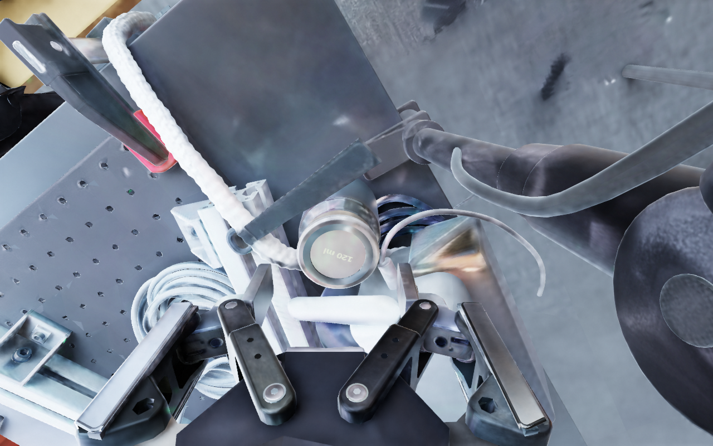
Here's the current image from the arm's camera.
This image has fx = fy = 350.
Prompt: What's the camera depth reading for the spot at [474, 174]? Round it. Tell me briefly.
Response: I'd say 0.14 m.

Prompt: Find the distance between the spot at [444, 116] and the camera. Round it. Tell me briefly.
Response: 1.02 m or so.

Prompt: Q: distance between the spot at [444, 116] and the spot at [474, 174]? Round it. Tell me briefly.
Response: 0.96 m

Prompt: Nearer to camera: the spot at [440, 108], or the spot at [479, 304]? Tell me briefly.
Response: It looks like the spot at [479, 304] is nearer.

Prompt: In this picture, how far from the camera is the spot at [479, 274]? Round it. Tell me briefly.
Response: The camera is 0.23 m from the spot at [479, 274].

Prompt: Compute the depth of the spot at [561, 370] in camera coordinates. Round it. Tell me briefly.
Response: Looks like 1.49 m.

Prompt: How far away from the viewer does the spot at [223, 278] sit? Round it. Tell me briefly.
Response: I'd say 0.28 m.

